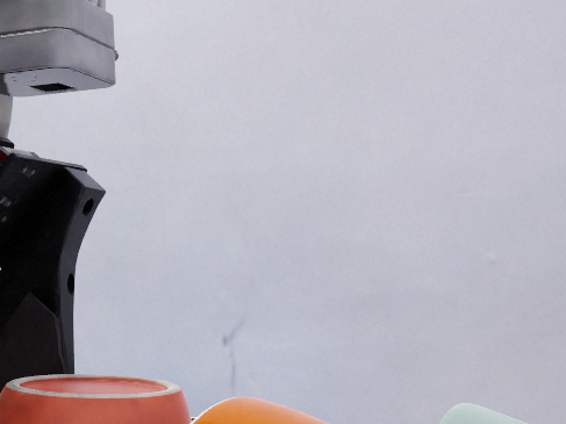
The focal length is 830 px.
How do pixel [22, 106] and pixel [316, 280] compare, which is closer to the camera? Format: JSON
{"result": "pixel [316, 280]"}
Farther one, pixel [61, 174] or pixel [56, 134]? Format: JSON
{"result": "pixel [56, 134]"}
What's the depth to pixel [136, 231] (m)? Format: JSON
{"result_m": 0.881}
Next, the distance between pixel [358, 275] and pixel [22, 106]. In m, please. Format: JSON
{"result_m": 0.475}
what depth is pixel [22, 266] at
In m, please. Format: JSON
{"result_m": 0.328}
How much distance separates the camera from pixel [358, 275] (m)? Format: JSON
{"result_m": 0.758}
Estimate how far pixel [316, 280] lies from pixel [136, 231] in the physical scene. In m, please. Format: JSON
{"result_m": 0.219}
